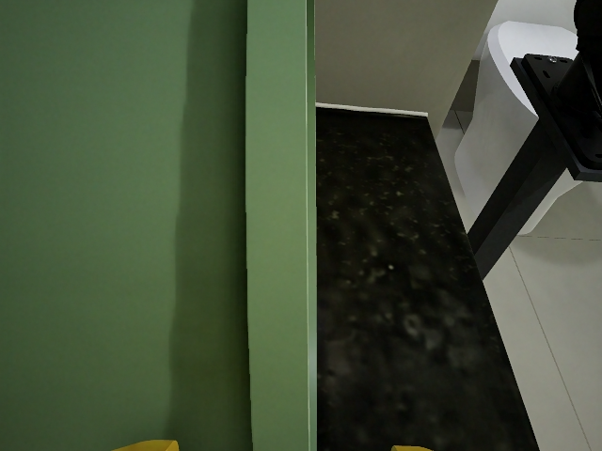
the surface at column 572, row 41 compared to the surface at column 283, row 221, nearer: the surface at column 283, row 221
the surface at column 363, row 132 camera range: 20.9 inches
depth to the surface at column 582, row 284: 56.2 inches
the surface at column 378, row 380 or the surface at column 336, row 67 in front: the surface at column 378, row 380
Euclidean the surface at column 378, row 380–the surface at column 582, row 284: 51.5 inches
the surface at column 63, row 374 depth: 4.1 inches
